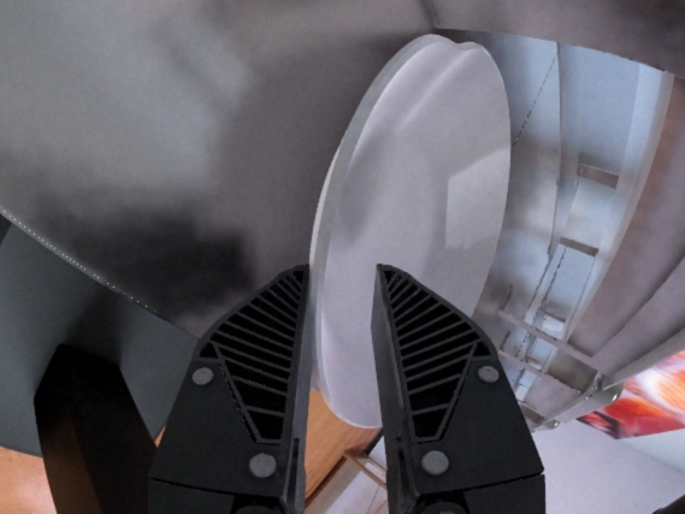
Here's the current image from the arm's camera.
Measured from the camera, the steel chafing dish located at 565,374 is 49.7 centimetres away.
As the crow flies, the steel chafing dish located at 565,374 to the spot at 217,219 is 63.3 centimetres.
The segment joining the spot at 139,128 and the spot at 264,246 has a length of 5.6 centimetres.
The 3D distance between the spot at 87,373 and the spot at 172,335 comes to 21.4 centimetres.
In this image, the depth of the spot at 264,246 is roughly 11.1 centimetres.
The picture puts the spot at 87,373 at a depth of 44.8 centimetres.
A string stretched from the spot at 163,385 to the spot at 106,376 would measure 18.5 centimetres.
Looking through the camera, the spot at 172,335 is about 64.3 centimetres away.
